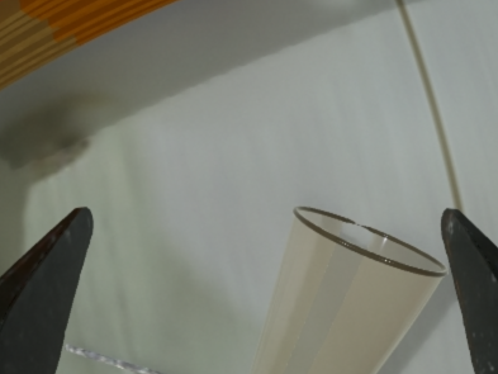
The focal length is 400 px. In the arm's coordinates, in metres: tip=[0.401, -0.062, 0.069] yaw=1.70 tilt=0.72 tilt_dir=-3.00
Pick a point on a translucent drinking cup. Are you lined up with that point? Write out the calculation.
Translucent drinking cup: pixel (328, 293)
Spot straight below the gripper: (273, 198)
Gap right in the image ≈ 0.019 m
Gap up in the image ≈ -0.031 m
Image right, in the arm's axes = (cos(yaw), sin(yaw)) = (cos(1.70), sin(1.70)) = (-0.129, 0.992)
Image up, in the arm's axes = (-sin(yaw), cos(yaw)) = (-0.992, -0.129)
Move = gap right × image right + gap up × image up = 0.019 × (-0.129, 0.992) + (-0.031) × (-0.992, -0.129) = (0.028, 0.023) m
Target = tip + move = (0.401, -0.062) + (0.028, 0.023) = (0.429, -0.039) m
Distance to move = √(0.028² + 0.023²) = 0.036 m
Lined up (within 0.02 m)? 0.036 ≥ 0.02, so no
